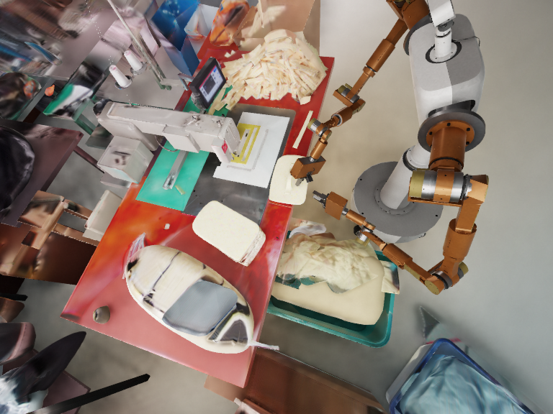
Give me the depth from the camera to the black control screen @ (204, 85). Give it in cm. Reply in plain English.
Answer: 124 cm or so.
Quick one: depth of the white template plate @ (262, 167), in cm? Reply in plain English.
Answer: Somewhere near 133 cm.
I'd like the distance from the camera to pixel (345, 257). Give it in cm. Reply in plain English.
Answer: The depth is 135 cm.
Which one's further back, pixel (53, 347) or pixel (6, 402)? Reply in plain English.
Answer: I think pixel (53, 347).
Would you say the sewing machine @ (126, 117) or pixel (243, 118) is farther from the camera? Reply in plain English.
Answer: Pixel (243, 118), by depth.
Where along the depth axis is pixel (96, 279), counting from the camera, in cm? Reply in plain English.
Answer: Around 120 cm.
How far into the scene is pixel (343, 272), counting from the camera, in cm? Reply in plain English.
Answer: Roughly 131 cm from the viewpoint.
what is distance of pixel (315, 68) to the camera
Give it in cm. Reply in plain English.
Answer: I'd say 144 cm.
